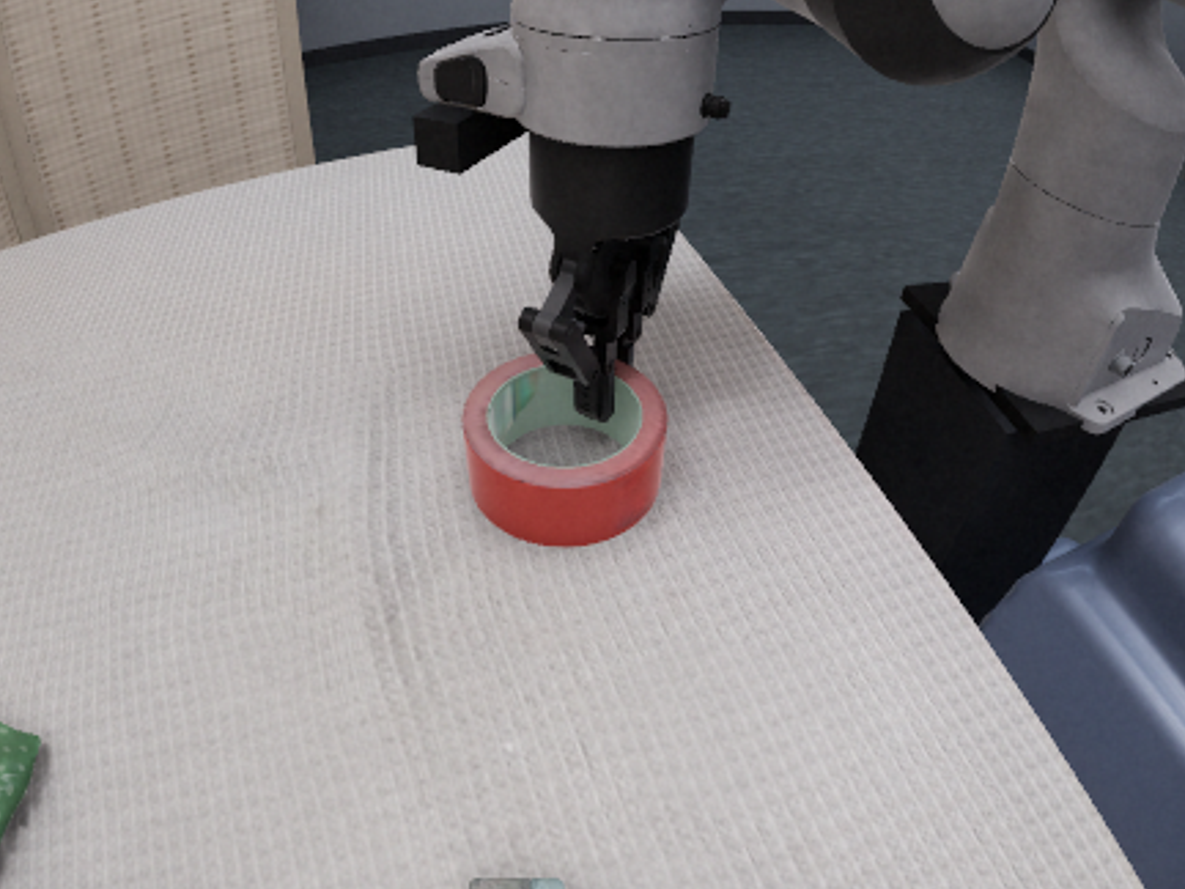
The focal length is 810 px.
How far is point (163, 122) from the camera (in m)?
1.07
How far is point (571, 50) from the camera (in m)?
0.28
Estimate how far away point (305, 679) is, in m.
0.34
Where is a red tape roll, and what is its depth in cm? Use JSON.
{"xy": [519, 410], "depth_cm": 45.1}
